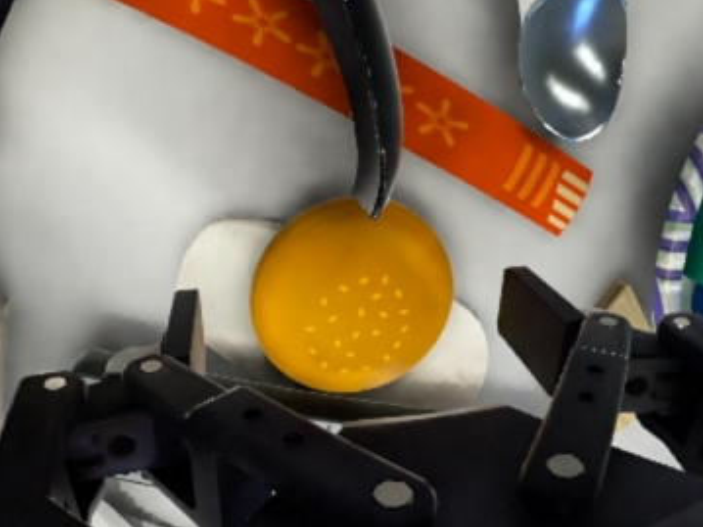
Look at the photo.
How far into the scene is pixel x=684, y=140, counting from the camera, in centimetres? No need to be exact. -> 22 cm from the camera.
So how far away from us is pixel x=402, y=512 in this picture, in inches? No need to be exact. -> Maybe 3 in.
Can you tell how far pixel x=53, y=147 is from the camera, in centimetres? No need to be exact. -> Its depth is about 17 cm.
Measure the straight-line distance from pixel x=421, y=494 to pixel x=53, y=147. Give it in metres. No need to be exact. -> It comes to 0.16 m.
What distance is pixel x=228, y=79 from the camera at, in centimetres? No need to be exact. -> The depth is 18 cm.
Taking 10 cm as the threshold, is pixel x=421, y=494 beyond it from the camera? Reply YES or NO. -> NO
